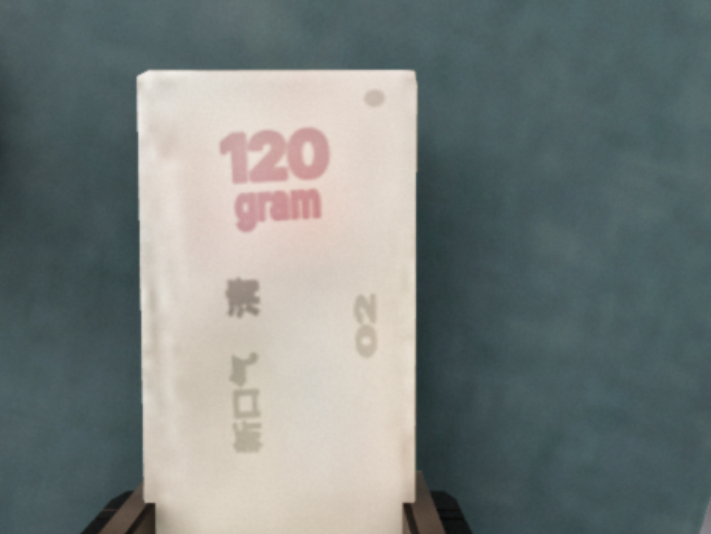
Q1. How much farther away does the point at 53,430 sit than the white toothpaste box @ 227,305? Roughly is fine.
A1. 6 cm

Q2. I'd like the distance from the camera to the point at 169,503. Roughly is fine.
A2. 13 cm

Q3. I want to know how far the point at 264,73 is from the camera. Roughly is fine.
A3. 13 cm

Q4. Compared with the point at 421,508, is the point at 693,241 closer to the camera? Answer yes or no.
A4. no

